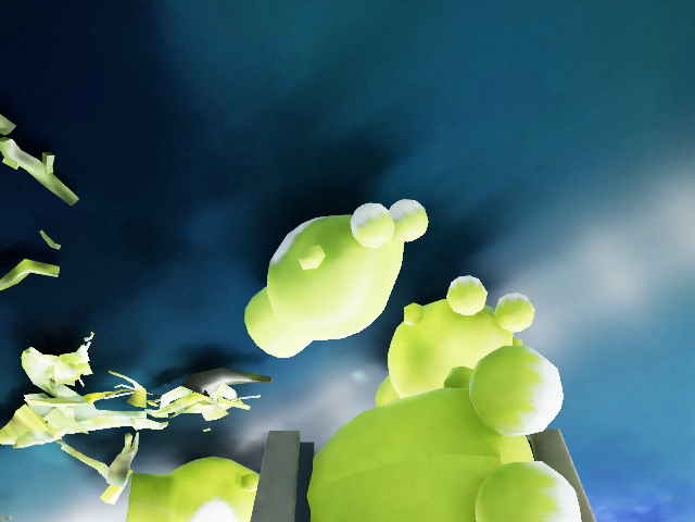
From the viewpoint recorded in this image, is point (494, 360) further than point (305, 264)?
No

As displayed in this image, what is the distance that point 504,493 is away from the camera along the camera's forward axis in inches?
2.94

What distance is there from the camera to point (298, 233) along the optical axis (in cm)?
19.1

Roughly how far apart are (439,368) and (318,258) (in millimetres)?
48

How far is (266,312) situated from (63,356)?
7.1cm

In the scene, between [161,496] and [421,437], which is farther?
[161,496]

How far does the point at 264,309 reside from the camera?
20.3 centimetres

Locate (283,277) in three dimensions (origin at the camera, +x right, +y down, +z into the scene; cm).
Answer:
(-1.6, 0.4, 18.7)

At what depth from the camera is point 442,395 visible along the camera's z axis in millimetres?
93

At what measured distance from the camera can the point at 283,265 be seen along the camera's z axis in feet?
0.616

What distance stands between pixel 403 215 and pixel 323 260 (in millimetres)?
23

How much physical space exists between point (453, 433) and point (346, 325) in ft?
0.339

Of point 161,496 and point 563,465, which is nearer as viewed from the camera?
point 563,465

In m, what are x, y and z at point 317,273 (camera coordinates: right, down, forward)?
(-0.007, 0.003, 0.183)

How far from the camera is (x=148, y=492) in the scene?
243mm

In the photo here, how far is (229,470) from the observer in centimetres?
25.0

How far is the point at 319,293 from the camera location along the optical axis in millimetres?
183
